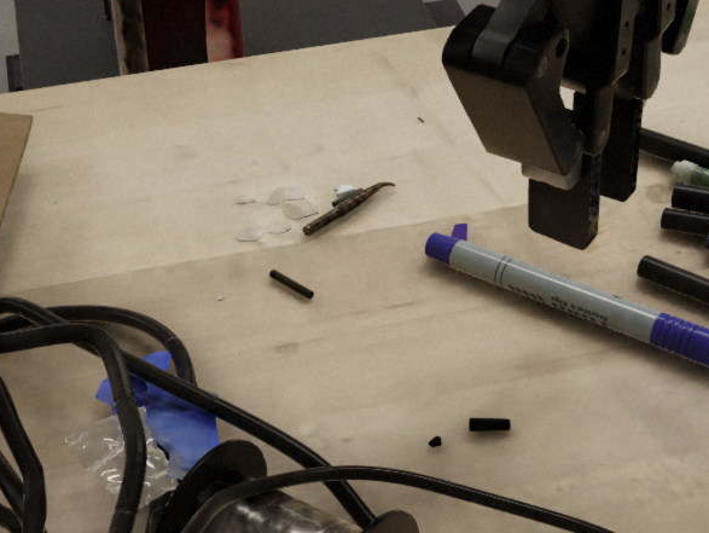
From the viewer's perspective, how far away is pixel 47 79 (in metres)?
2.116

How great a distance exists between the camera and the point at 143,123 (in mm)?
653

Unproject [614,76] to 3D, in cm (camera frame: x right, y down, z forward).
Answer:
(7.5, -5.5, 45.2)

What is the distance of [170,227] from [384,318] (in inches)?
3.87

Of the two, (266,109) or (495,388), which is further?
(266,109)

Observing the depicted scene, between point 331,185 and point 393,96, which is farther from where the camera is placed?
point 393,96

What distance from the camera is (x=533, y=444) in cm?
50.0

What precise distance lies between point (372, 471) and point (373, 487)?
41 mm

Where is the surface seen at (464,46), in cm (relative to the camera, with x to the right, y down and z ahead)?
(2.9, -5.9, 42.0)

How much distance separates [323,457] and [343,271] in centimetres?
9.4

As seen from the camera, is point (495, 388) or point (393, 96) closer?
point (495, 388)

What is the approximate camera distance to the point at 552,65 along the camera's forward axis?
0.421 metres

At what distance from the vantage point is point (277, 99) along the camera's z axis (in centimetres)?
66.3

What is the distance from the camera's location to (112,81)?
67.9 centimetres

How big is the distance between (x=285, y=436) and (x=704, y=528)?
12.9cm

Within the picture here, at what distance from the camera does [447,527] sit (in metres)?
0.475

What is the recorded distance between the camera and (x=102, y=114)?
660 mm
